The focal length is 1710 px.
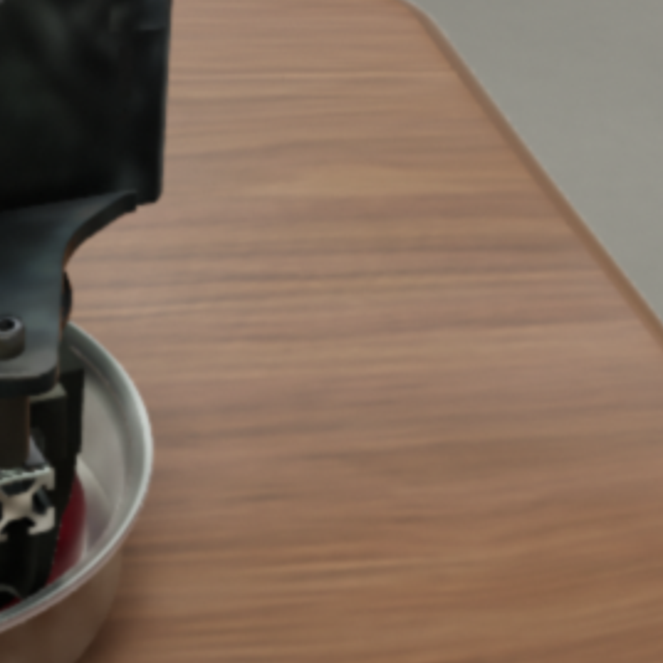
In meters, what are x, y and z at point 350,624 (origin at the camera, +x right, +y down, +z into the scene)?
(0.003, 0.050, 0.289)

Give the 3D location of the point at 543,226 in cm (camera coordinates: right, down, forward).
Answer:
(4.9, -2.4, 40.4)

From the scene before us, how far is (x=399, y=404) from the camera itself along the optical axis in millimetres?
342

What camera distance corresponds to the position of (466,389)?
34.8 cm

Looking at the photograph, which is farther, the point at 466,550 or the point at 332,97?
the point at 332,97

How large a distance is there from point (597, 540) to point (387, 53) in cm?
19.1

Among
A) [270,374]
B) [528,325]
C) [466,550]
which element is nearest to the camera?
[466,550]

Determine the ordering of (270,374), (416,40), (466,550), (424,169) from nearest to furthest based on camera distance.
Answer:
(466,550) → (270,374) → (424,169) → (416,40)

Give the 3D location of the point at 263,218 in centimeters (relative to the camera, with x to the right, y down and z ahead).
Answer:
(-1.5, -2.5, 39.1)

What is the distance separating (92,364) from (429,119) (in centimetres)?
17.0

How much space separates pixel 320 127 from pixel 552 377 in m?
0.106

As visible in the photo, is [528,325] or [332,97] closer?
[528,325]

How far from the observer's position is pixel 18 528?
0.256 m

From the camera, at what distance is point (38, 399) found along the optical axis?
9.09 inches

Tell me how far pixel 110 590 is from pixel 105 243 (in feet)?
0.389

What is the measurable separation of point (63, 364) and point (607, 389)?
152 mm

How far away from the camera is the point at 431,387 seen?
0.348 m

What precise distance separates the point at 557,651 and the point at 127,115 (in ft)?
0.389

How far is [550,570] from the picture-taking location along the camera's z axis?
30.7cm

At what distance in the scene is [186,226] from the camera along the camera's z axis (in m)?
0.385

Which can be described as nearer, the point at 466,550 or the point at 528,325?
the point at 466,550

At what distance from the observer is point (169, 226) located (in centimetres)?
38.4

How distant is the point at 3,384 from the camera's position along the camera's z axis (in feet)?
0.689
